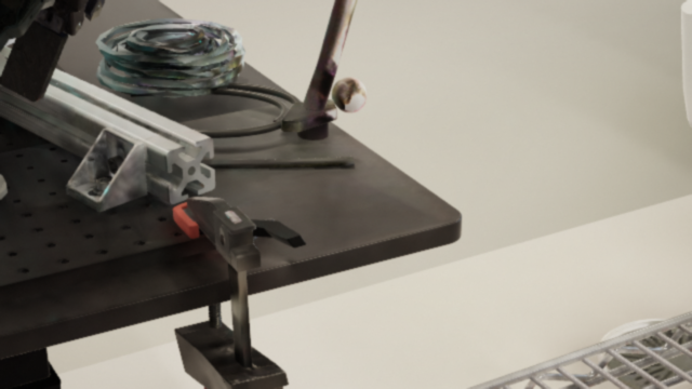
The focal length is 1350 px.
the thin black strip at (263,165) z distance from camera (metres): 1.00
measured distance the thin black strip at (263,165) to the spot at (87,176) (metres): 0.13
depth of the spot at (85,220) (metres): 0.90
the spot at (87,176) range from camera (metres): 0.94
